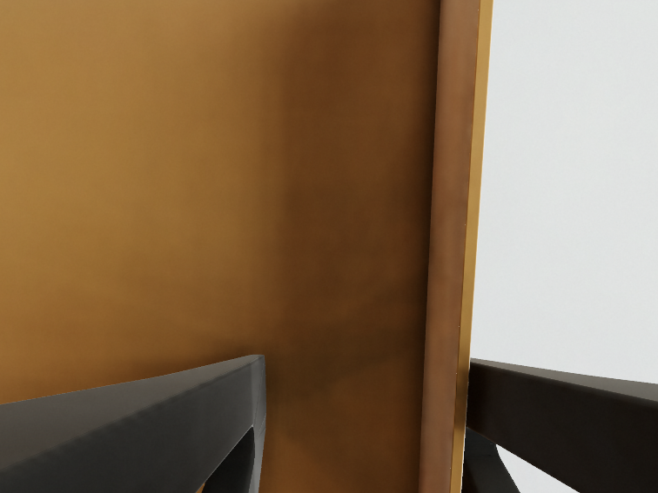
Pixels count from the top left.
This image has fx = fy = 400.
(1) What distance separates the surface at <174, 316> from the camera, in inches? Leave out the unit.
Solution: 3.0
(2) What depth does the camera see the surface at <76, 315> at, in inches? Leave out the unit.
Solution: 3.0
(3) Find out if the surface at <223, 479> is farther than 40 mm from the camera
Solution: Yes.
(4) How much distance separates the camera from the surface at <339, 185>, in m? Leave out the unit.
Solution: 0.072
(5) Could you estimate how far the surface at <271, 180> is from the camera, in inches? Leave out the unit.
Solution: 2.8
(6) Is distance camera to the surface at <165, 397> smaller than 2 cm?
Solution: No.
